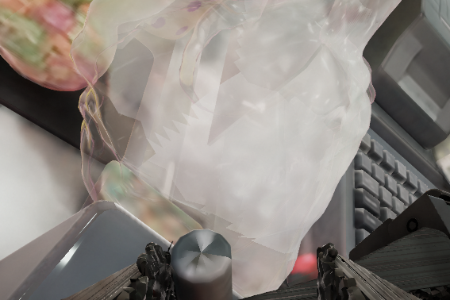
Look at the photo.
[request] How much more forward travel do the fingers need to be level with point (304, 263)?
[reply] 23.4 cm.
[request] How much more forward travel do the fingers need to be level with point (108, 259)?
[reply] 9.1 cm.
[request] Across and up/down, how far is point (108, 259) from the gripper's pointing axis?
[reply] Left by 6.0 cm / down by 5.4 cm.
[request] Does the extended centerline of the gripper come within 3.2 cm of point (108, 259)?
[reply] No.
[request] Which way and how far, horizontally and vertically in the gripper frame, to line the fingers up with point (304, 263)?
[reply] Right by 4.0 cm / down by 15.1 cm.
